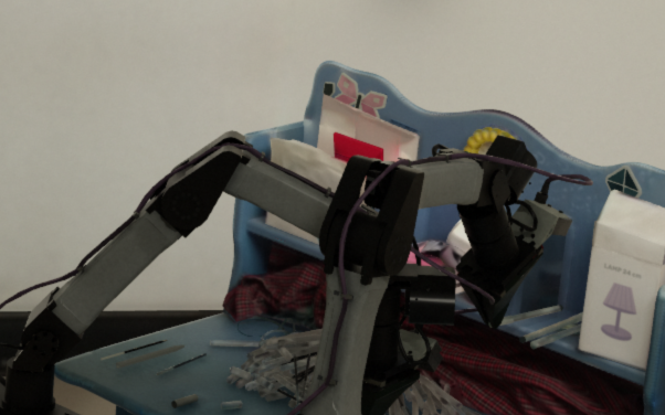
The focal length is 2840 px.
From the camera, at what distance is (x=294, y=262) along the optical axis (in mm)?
4091

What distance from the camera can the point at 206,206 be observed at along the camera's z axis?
11.680 ft

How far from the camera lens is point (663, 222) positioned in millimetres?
3635

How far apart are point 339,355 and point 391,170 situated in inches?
8.93

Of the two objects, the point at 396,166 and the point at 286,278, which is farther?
the point at 286,278

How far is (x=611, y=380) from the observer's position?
3.75 meters

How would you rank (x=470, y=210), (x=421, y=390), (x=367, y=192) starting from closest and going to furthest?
(x=367, y=192) < (x=470, y=210) < (x=421, y=390)

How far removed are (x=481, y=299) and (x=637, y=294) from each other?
0.20 metres

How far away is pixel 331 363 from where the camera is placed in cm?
331.8

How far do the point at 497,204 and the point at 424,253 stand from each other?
406mm

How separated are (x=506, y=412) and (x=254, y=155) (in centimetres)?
54.2

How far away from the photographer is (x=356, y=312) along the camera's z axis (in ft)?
10.87

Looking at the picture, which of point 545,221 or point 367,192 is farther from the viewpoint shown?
point 545,221

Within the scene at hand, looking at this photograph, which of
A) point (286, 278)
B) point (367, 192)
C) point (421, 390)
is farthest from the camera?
point (286, 278)

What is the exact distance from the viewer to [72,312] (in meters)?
3.62

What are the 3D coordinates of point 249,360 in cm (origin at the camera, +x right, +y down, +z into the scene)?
(-11.5, 21.0, 390.1)

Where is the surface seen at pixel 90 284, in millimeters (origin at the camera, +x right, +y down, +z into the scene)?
(-309, 98, 3620)

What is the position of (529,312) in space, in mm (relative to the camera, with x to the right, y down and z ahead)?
(261, 140, 3751)

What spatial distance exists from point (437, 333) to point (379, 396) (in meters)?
0.33

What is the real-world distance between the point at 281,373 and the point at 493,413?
294mm

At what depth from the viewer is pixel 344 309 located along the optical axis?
331.2cm

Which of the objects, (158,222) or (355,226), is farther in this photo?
(158,222)

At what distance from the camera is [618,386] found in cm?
374.7
